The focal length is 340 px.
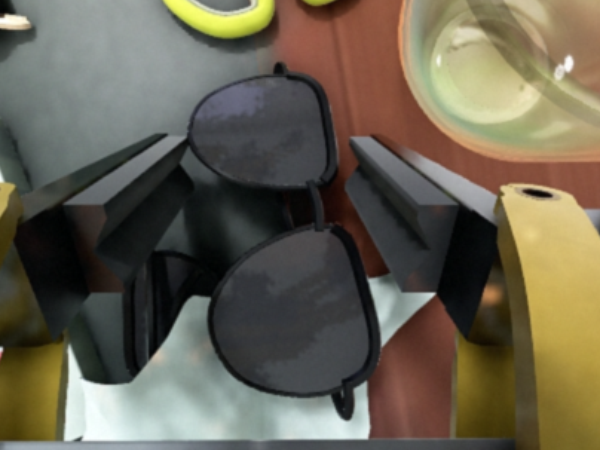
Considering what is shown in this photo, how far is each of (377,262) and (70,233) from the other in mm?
115

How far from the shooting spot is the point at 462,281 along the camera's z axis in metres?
0.06

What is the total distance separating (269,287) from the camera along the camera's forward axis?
10.6 cm

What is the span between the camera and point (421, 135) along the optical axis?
0.493ft

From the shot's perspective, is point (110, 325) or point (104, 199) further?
point (110, 325)

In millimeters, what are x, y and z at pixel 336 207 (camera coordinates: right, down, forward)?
(15, -7, 146)

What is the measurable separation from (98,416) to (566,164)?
0.21 m

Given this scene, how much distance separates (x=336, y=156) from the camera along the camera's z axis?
11.9 cm

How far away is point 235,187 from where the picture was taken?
0.468 ft

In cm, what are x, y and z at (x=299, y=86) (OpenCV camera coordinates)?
(-0.1, -5.4, 13.3)

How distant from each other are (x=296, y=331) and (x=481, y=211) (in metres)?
0.07

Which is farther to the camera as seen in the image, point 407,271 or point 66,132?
point 66,132

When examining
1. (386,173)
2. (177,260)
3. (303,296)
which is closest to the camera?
(386,173)

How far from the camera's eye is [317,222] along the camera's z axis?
0.364 ft

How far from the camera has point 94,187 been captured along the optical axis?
0.224 feet

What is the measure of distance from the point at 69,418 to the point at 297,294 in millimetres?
100

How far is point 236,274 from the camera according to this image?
0.10 metres

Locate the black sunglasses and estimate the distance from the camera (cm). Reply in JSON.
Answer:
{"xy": [275, 302], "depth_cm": 10.5}
